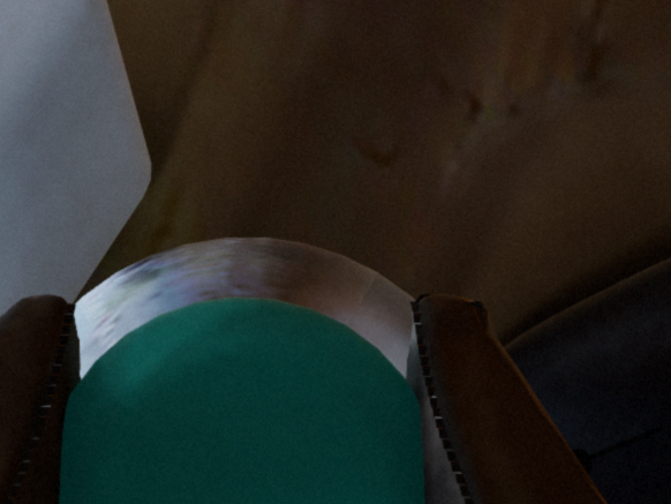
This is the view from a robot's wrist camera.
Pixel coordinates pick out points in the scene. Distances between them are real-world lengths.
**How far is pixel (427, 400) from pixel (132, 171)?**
188mm

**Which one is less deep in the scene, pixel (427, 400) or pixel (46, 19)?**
pixel (427, 400)

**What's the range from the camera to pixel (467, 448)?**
81mm

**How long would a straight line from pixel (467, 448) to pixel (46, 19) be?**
104mm

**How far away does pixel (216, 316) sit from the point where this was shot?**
91mm

